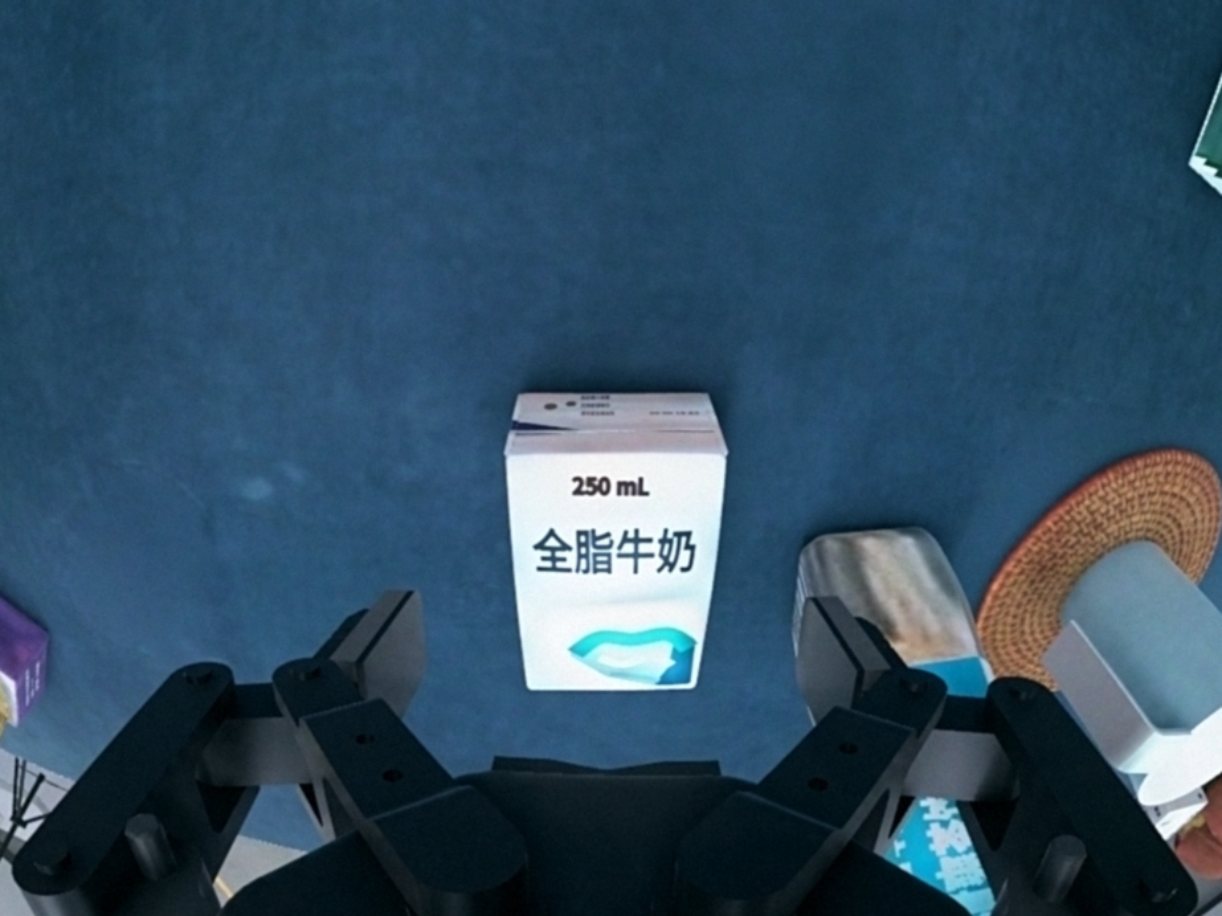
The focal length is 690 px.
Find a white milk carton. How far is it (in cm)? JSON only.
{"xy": [636, 531], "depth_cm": 20.6}
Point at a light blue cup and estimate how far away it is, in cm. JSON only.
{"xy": [1189, 662], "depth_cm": 19.0}
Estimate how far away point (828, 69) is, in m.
0.173
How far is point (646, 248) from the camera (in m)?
0.204
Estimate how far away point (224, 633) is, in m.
0.303
